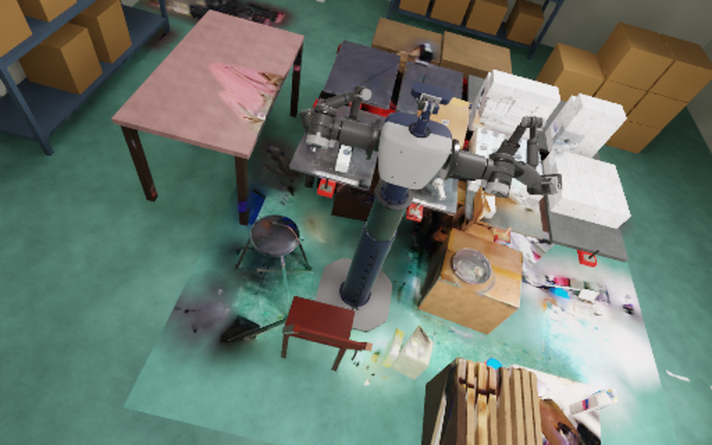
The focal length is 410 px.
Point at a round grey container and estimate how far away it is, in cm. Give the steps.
Location: (462, 256)
Endpoints: (453, 267), (490, 267)
Span in the image = 490 − 453 = 37 px
True span ≈ 22.3 cm
Distance from the camera = focal length × true span ÷ span in the image = 410 × 22.3 ÷ 37 = 247.1 cm
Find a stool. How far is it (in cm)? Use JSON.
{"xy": [267, 238], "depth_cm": 238.7}
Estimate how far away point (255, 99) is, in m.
2.61
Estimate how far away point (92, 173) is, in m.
2.94
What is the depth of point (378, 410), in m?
2.34
